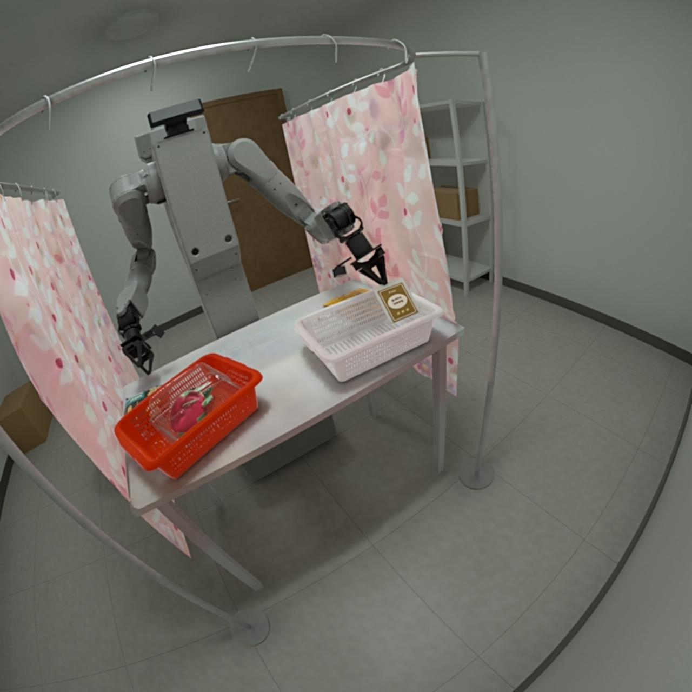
Say the depth of pixel <498, 379>. Somewhere near 1794 millimeters.
Of pixel <462, 186> and the white plastic basket at <339, 362>, is the latter farther from the camera? no
what depth is pixel <506, 472> at 1301 millimeters or so.
Can you tell how far the pink floral curtain at <426, 173> is from the camera? Approximately 702 millimeters.
